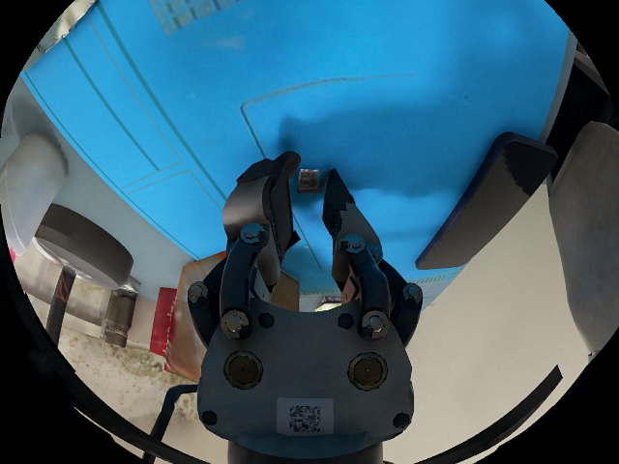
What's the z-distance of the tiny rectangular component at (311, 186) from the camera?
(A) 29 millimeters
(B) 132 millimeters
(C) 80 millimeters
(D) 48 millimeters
(B) 132 millimeters
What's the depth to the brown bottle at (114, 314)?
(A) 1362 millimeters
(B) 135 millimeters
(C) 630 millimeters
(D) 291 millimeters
(D) 291 millimeters
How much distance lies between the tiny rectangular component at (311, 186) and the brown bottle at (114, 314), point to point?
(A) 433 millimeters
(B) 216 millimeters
(A) 433 millimeters
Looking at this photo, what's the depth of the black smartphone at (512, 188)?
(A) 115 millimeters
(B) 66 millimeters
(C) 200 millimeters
(A) 115 millimeters
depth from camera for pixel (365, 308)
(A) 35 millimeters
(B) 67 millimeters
(B) 67 millimeters
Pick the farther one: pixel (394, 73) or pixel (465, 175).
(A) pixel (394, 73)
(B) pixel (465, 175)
(B) pixel (465, 175)
